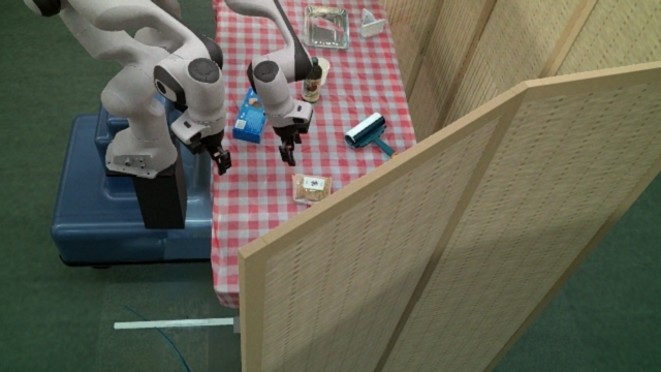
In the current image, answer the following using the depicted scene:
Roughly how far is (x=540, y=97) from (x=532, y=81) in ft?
0.125

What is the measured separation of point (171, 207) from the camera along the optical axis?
6.771 feet

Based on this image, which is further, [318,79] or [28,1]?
[318,79]

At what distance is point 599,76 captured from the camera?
94.2 centimetres

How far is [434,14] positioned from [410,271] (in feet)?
5.784

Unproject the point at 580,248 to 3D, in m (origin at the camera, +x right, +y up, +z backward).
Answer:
(0.660, -0.165, -1.554)

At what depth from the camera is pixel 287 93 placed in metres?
1.606

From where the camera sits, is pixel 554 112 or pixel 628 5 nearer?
pixel 554 112

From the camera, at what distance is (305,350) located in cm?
117.9

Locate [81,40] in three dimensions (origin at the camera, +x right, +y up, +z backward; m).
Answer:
(-0.660, 0.384, -1.559)

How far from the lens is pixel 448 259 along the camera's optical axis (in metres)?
1.362

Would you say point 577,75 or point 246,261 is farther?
point 577,75

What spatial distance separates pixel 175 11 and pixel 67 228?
873mm

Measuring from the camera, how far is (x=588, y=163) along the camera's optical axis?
118.4 cm

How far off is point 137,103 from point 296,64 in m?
0.449

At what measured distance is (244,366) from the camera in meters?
0.987

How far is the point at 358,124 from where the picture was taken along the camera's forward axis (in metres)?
2.072
